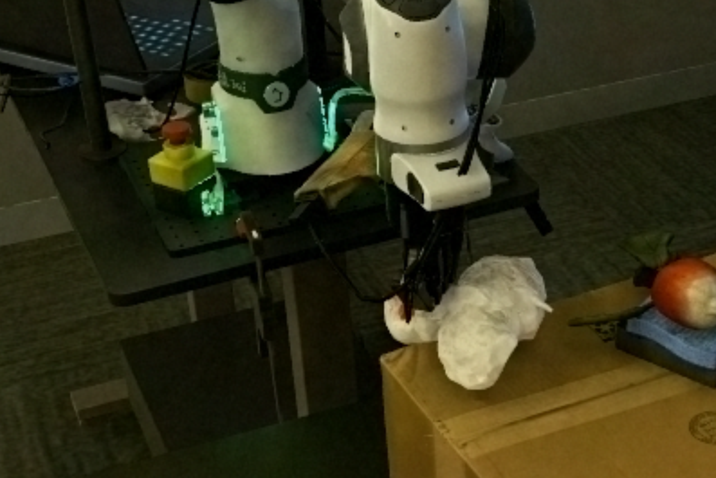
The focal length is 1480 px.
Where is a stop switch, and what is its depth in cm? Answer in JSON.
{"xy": [186, 161], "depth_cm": 192.2}
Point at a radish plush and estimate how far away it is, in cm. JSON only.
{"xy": [704, 300], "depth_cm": 143.6}
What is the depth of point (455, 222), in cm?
140.4
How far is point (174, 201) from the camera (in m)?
1.944
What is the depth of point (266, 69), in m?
1.917
